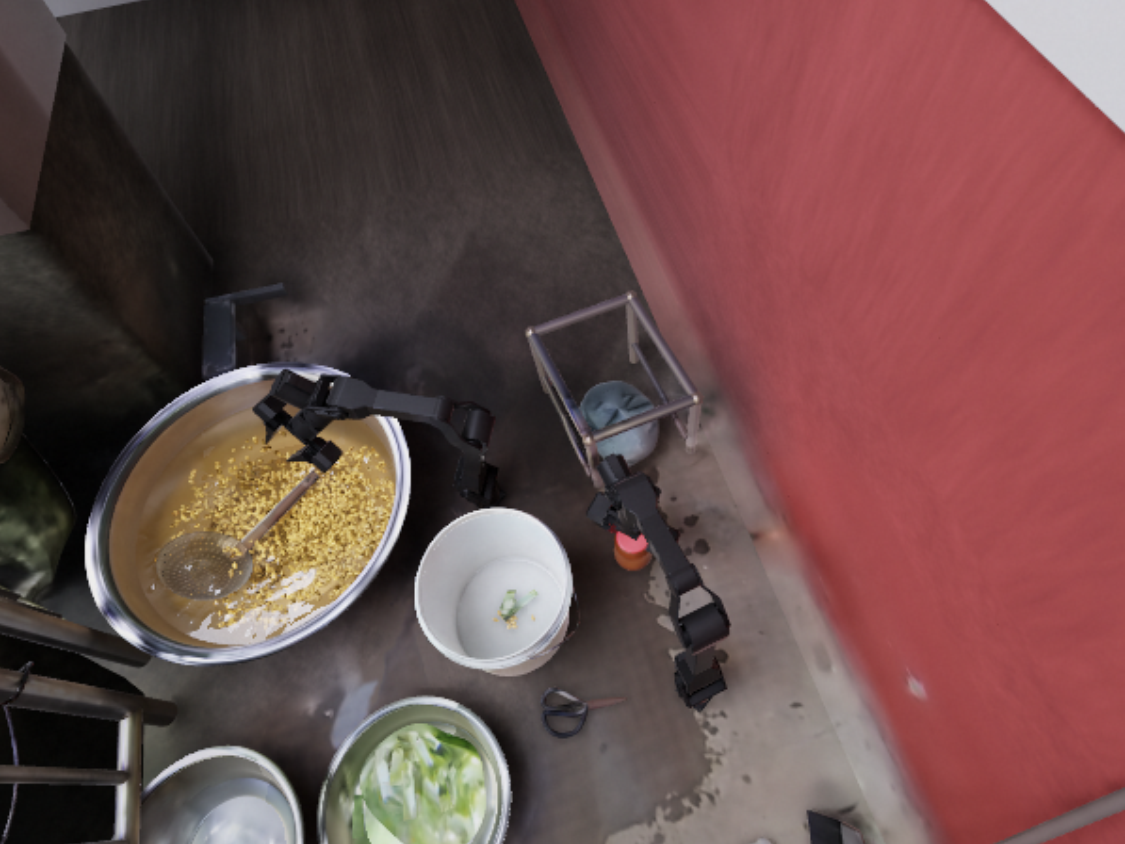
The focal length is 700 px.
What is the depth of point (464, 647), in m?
1.47
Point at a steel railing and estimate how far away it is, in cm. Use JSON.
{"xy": [130, 714], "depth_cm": 129.8}
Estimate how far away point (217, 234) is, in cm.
211.7
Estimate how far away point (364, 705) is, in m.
1.43
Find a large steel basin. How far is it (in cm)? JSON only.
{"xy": [161, 430], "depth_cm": 155.5}
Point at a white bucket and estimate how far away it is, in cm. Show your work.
Pixel: (472, 573)
Edge pixels: (476, 510), (512, 675)
Size in the image = √((512 - 476)² + (675 - 510)²) = 169 px
Actual size ≈ 33.9 cm
Distance = focal length · actual size / size in the image = 700 · 33.9 / 169 = 140.4 cm
